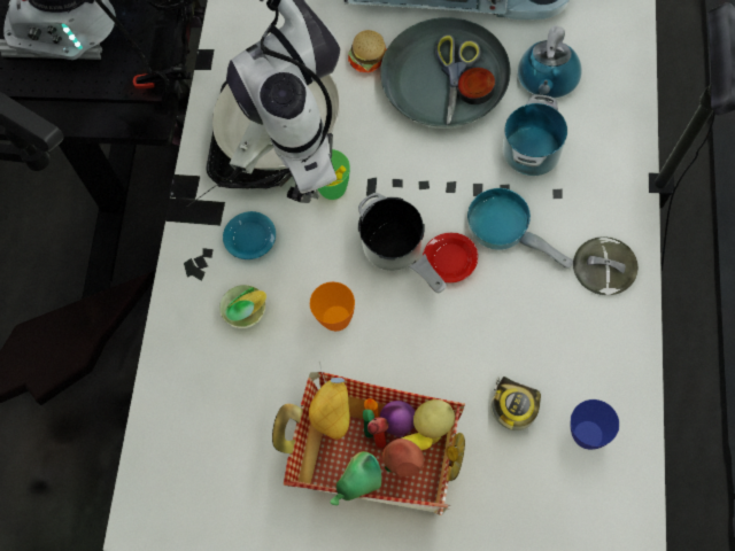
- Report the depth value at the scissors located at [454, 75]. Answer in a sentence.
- The camera is separated from the scissors located at [454, 75] by 1.97 m.
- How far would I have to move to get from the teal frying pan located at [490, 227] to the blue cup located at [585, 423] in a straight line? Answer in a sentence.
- In the real scene, the teal frying pan located at [490, 227] and the blue cup located at [585, 423] are separated by 0.39 m, point to point.
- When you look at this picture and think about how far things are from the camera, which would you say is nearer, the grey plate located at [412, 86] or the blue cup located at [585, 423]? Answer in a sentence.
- Of the grey plate located at [412, 86] and the blue cup located at [585, 423], the camera is closer to the blue cup.
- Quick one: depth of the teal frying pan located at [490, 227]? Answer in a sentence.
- From the look of it, the teal frying pan located at [490, 227] is 1.85 m from the camera.
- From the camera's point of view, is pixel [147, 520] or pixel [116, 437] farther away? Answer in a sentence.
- Of pixel [116, 437] and pixel [147, 520], the one with the larger depth is pixel [116, 437].
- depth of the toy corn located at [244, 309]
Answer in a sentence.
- The range from the camera to the toy corn located at [244, 309] is 1.77 m.
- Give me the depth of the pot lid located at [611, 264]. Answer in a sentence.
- The distance between the camera and the pot lid located at [611, 264] comes out to 1.79 m.
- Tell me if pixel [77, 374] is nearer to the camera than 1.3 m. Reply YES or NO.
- NO
